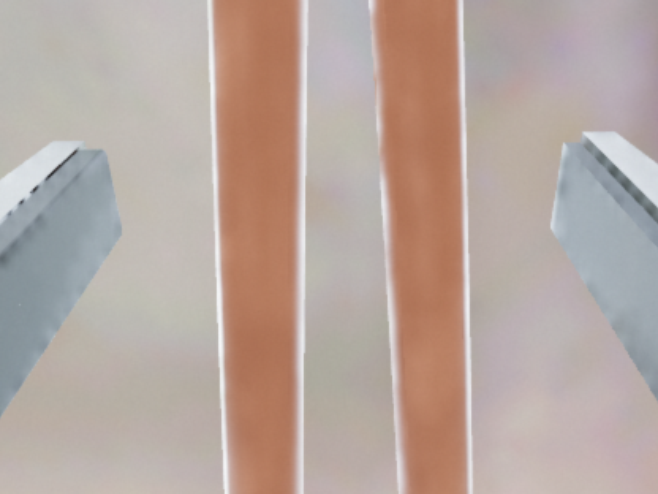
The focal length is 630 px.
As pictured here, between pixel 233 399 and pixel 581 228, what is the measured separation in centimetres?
4.9

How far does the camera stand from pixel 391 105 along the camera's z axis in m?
0.077

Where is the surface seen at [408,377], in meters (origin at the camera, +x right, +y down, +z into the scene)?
(0.011, 0.018, 0.088)

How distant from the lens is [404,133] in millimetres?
77

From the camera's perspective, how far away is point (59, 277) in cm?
6.6

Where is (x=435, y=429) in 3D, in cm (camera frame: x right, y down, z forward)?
(1.5, 2.6, 8.9)

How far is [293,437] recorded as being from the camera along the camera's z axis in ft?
0.285

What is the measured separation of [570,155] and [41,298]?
0.061m

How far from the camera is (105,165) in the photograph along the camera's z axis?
7.9 centimetres

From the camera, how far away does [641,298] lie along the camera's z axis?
5.7 centimetres

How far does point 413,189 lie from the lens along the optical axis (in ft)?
0.260

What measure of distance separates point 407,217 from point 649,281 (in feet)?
0.106

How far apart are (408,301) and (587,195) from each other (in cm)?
2.7

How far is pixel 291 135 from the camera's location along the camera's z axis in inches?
2.89

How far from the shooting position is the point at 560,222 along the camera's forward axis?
7.8 centimetres

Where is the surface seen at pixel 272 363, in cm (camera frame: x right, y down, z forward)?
(-0.7, 1.5, 8.1)

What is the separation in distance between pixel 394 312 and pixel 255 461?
27 mm
